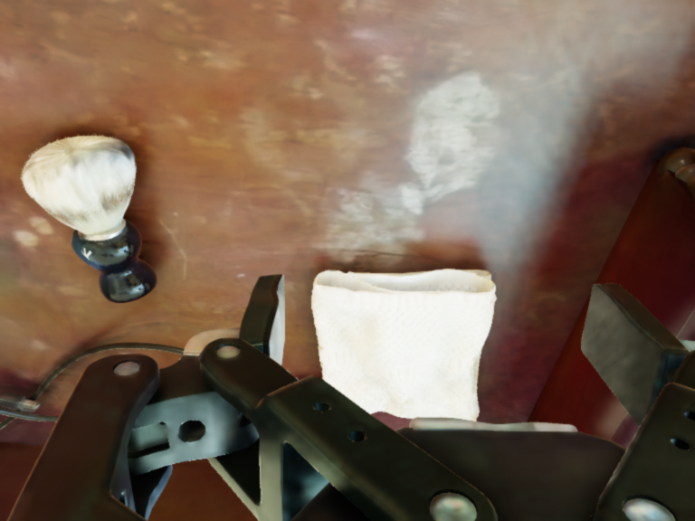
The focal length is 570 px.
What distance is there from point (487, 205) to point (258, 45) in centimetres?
16.6

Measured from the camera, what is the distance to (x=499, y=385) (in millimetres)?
455

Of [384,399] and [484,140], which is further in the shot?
[384,399]

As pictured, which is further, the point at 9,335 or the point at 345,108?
the point at 9,335

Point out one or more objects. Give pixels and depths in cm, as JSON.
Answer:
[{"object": "black handled shaving brush", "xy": [69, 183], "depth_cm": 29.9}, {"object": "white towel", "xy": [425, 356], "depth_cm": 38.4}, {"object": "black cable", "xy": [25, 405], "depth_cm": 45.4}]

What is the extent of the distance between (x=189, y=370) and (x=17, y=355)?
40.3 cm

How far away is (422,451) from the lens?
0.083 m

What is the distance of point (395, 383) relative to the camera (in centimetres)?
39.8

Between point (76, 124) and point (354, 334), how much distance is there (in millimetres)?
216

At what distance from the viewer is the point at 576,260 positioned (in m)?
0.379

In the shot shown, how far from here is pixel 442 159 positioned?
337 millimetres

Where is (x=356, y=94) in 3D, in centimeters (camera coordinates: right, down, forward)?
(0.5, -9.2, 31.4)

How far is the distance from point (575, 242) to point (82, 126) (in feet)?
1.028

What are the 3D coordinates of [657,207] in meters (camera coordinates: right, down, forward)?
(0.179, -0.031, 0.327)

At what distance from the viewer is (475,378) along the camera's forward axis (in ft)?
1.411

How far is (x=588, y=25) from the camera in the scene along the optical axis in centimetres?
29.0

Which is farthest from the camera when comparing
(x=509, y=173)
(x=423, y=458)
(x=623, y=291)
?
(x=509, y=173)

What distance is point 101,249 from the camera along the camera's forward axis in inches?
13.30
